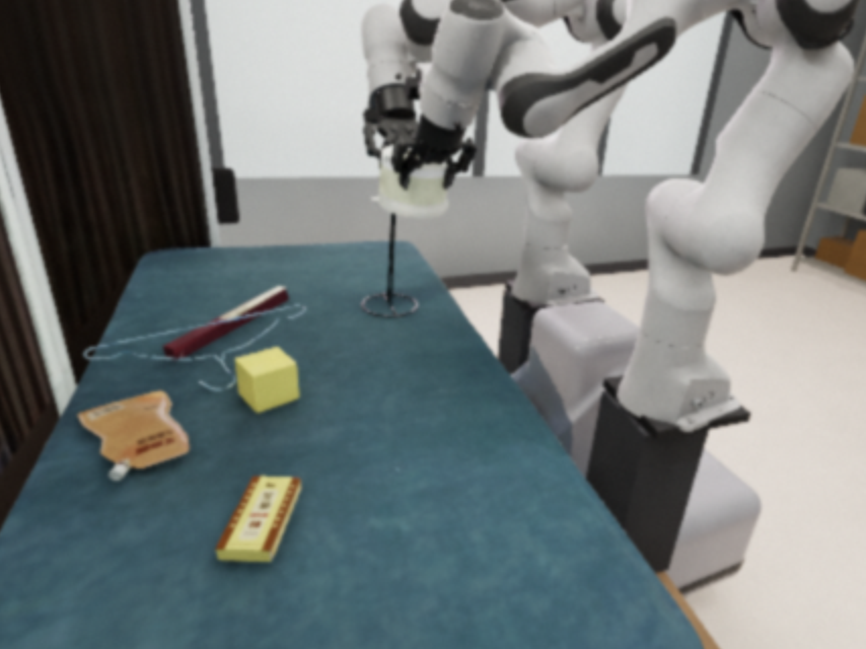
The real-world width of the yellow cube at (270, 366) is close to 0.10 metres.
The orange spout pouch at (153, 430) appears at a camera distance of 0.80 metres.
